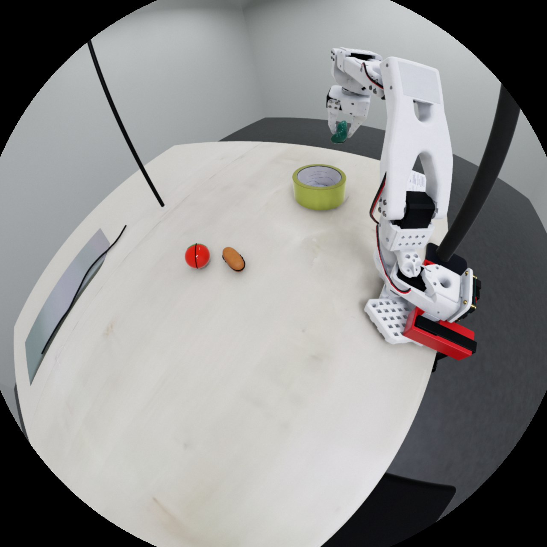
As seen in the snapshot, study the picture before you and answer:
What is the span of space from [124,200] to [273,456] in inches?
31.22

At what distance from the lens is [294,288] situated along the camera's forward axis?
26.8 centimetres

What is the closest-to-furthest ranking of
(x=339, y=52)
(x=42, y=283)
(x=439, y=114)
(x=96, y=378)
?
(x=439, y=114)
(x=339, y=52)
(x=96, y=378)
(x=42, y=283)

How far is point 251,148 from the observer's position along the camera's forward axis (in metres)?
0.567

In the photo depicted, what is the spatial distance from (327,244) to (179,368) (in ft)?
0.897

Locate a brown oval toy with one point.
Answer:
(238,264)

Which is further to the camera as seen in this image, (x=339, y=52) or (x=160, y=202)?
(x=160, y=202)

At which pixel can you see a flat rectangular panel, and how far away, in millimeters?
(74, 273), 386 millimeters

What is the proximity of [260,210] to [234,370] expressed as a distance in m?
0.277

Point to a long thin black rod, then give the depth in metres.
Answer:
[121,125], 0.272 metres

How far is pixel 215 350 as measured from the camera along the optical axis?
235 mm

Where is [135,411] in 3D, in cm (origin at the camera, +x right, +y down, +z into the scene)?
(-19.0, 19.1, 19.1)

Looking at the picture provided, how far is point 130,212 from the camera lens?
1.583ft

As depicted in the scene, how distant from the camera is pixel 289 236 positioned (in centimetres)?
32.1

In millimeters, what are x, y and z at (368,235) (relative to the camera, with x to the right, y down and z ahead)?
(152, -61, 300)

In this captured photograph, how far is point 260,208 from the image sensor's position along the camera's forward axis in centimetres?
37.4

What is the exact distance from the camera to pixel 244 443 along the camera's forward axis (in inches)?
6.58

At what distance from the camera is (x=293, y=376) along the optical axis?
8.09 inches

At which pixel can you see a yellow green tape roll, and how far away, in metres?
[309, 187], 0.315 metres

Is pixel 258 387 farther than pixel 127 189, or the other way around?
pixel 127 189

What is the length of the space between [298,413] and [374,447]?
0.097m
